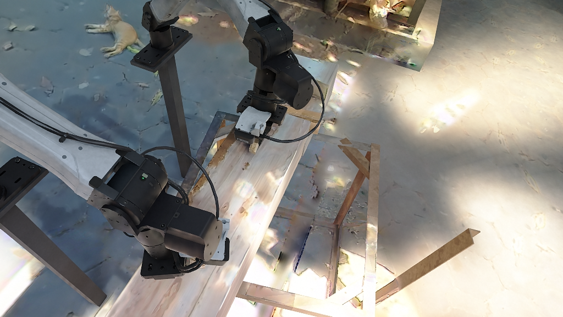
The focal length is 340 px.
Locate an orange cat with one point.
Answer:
(123, 36)

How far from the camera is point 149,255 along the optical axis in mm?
529

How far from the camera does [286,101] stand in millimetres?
647

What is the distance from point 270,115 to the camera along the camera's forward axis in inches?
28.17

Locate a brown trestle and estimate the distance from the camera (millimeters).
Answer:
[253,290], 759 millimeters

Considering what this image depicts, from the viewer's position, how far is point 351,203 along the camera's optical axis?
1303 millimetres

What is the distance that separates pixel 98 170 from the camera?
378 millimetres

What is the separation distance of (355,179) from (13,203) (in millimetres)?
966

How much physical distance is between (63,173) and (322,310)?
59.0 cm

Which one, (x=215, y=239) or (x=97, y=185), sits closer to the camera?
(x=97, y=185)

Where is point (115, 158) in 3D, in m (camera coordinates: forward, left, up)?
(0.394, 0.193, 0.000)

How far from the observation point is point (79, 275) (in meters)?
1.02

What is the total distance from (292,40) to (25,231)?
0.72 m

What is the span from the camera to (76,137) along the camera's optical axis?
1.209 feet

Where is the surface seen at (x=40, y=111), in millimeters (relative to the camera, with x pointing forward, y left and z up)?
(368, 262, 51)

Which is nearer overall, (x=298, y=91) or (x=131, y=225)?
(x=131, y=225)

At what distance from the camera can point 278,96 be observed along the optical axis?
0.67m

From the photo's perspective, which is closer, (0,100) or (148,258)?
(0,100)

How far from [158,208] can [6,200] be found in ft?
1.47
